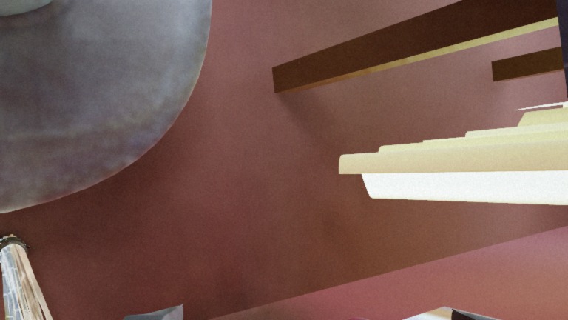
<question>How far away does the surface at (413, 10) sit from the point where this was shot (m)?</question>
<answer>About 1.038 m.</answer>
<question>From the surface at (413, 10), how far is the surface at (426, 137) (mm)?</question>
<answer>About 232 mm.</answer>
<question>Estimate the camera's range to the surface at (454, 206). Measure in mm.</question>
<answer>About 1074 mm.</answer>
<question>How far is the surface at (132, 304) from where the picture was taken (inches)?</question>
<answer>About 30.4 in.</answer>
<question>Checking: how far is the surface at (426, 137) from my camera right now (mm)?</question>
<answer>About 1044 mm.</answer>
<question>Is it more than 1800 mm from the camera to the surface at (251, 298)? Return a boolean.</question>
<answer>False</answer>
